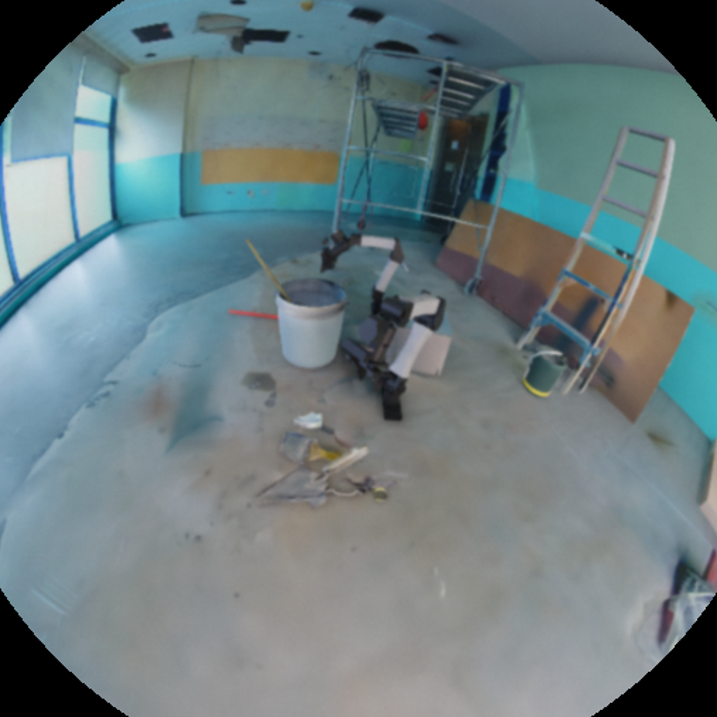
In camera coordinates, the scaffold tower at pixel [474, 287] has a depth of 86.7 inches.
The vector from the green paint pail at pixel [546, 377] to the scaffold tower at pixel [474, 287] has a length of 46.9 inches.
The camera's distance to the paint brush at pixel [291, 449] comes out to 35.0 inches.
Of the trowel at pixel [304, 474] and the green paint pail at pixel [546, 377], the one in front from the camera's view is the trowel.
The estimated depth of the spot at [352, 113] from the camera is 62.7 inches.
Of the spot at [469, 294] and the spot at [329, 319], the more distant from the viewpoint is the spot at [469, 294].
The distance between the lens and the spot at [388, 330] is 31.6 inches.
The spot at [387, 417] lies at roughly 41.8 inches from the camera.
